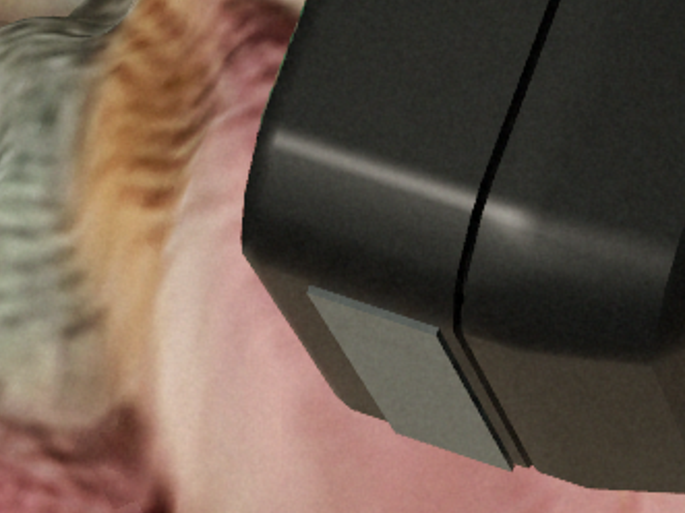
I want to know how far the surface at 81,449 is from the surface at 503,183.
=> They're about 21.4 cm apart.
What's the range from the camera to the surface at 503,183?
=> It's about 27.0 cm away.
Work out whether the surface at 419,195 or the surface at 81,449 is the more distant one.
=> It would be the surface at 81,449.
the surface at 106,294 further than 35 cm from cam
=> yes
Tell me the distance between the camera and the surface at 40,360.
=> It's about 48.5 cm away.
